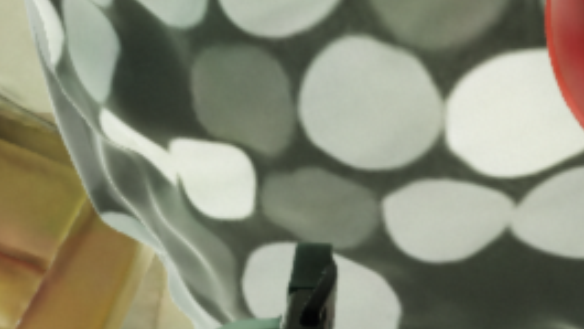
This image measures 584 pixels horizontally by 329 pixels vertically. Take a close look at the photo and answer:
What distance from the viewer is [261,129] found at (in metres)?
0.316

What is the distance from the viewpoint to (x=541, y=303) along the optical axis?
13.43 inches

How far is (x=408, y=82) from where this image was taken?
0.887 ft

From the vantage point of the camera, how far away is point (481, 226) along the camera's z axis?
1.050 ft

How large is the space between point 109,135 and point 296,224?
0.113m

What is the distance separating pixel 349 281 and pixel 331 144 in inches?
3.63

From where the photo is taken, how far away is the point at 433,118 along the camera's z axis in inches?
11.07

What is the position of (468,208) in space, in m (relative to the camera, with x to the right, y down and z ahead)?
(0.065, 0.016, 0.304)

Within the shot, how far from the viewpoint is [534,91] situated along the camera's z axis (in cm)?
26.3

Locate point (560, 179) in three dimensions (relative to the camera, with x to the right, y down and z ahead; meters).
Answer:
(0.095, 0.005, 0.288)

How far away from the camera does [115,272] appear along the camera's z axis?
4.469 feet

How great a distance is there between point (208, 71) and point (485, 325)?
0.530ft

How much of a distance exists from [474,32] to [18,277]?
1201mm

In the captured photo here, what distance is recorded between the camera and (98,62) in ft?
1.214

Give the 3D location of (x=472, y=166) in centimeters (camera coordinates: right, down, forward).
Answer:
(6.3, 0.1, 28.7)

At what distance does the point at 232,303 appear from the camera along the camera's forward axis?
424 mm
